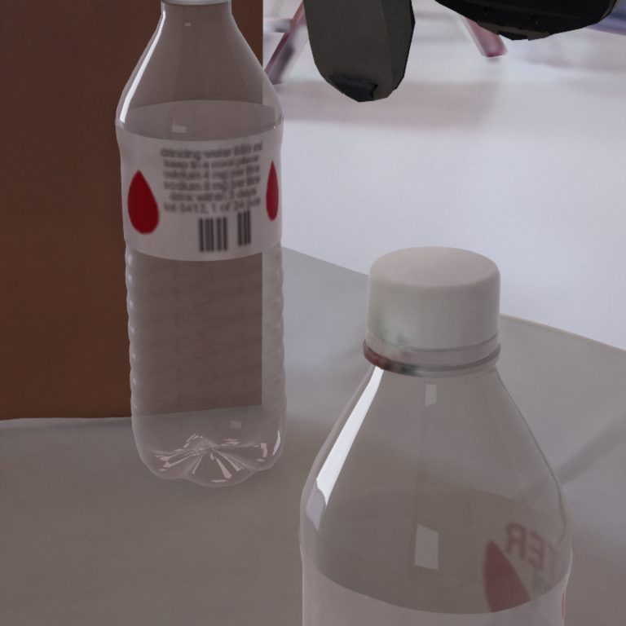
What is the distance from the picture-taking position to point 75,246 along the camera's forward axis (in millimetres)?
920

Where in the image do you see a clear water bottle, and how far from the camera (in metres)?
(220, 278), 0.844 metres

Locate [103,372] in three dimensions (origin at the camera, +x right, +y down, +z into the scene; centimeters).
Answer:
(-9.6, 2.8, 94.5)

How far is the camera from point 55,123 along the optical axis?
2.945ft

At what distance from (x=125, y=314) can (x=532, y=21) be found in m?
0.483

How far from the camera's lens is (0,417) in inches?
37.14

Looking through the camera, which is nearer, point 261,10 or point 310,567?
point 310,567

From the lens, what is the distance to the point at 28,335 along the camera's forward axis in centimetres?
93.2

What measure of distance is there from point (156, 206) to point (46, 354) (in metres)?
0.132

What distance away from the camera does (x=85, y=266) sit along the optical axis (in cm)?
92.4

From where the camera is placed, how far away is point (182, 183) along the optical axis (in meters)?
0.827

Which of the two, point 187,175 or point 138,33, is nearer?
point 187,175

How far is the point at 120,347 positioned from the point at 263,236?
0.408 ft

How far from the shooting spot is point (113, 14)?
884 mm

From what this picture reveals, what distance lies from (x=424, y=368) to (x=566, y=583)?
0.220 feet

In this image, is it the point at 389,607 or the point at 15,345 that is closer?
the point at 389,607

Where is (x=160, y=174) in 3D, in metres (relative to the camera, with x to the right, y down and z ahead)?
(-0.062, -0.056, 0.829)

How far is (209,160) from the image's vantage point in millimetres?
823
